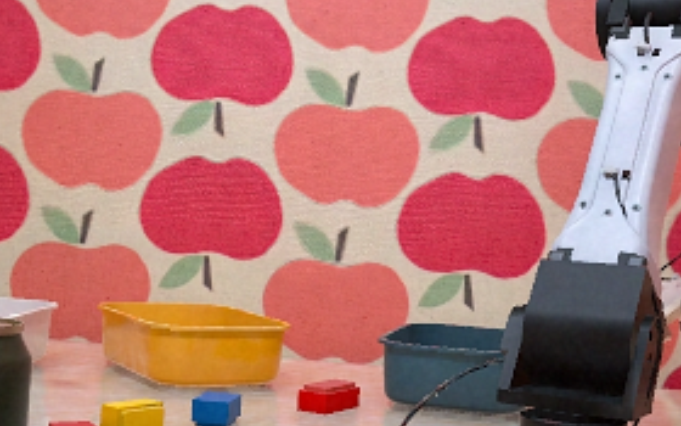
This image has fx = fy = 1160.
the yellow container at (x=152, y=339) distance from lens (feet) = 3.9
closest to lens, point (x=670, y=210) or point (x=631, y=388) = point (x=631, y=388)
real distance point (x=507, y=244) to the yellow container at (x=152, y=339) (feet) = 1.7
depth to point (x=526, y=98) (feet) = 4.9
